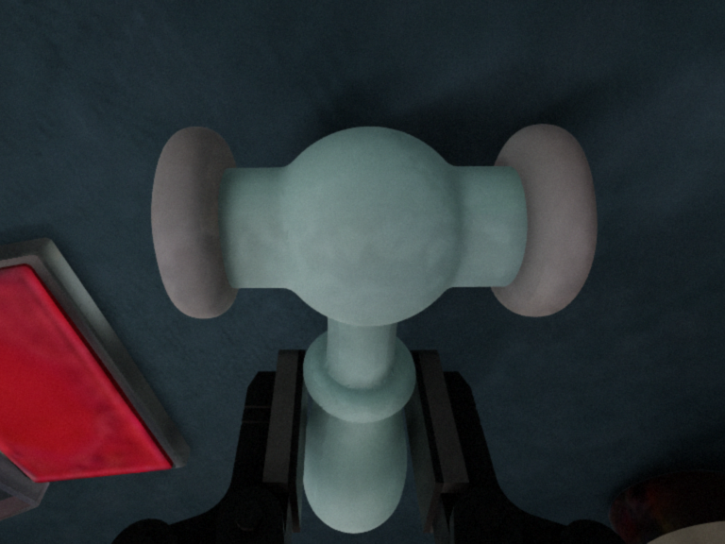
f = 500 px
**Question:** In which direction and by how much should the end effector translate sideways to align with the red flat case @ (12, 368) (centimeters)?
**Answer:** Maybe 12.4 centimeters left.

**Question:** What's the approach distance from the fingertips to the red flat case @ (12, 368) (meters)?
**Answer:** The red flat case @ (12, 368) is 0.040 meters ahead.

